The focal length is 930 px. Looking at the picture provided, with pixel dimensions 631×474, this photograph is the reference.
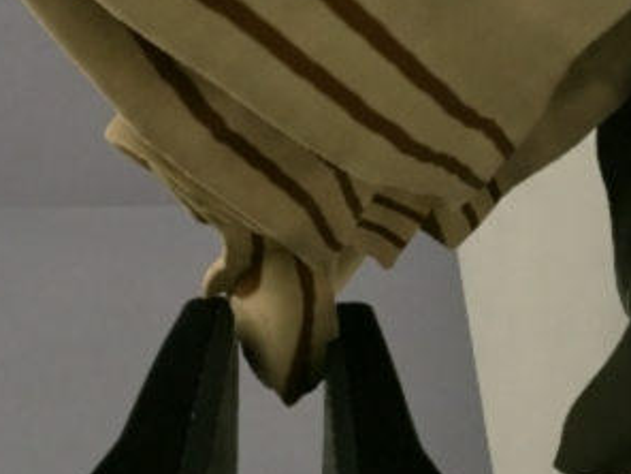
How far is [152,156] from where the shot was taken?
6.3cm

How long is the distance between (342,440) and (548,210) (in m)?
0.223

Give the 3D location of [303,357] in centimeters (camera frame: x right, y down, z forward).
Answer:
(-0.1, 1.3, 10.1)

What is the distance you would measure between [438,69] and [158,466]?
47 millimetres

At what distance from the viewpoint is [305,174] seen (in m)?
0.070

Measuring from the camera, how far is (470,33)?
0.184ft

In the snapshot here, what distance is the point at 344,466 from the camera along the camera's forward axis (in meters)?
0.087

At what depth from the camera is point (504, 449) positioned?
0.413 meters

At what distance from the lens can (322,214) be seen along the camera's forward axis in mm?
81

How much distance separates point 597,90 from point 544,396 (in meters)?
0.227

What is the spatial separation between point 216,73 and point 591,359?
0.221 metres

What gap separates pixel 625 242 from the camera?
0.148m

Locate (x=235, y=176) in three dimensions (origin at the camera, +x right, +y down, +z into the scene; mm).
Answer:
(-6, -4, 65)

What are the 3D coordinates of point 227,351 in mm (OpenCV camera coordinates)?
(-9, 12, 99)

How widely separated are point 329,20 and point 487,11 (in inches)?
0.45

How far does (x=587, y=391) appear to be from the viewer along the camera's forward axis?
5.21 inches

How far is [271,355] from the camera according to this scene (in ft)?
0.333

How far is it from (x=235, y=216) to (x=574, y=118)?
0.171ft
